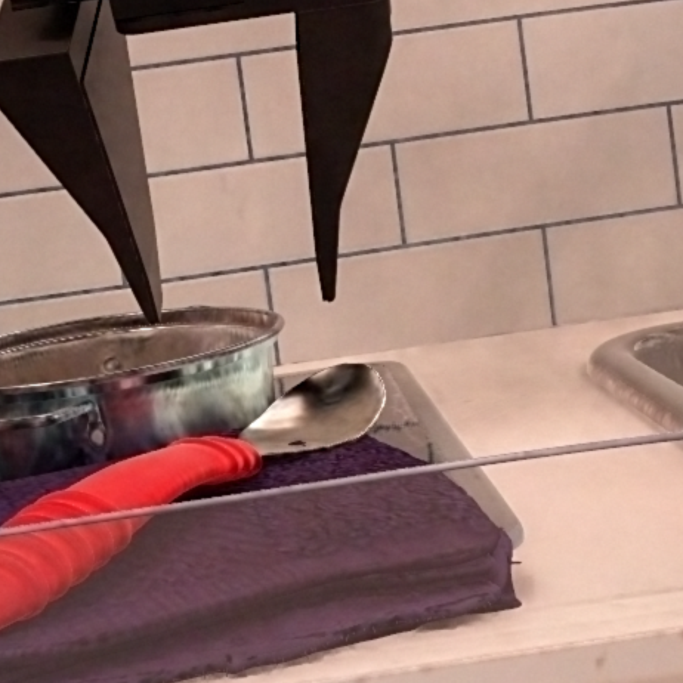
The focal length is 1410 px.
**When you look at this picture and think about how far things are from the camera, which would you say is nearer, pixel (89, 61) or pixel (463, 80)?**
pixel (89, 61)

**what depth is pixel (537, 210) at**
50.2 cm

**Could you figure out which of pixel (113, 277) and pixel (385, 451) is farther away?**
pixel (113, 277)

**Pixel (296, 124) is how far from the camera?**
49.0 cm

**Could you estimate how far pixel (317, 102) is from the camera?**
31.5 cm

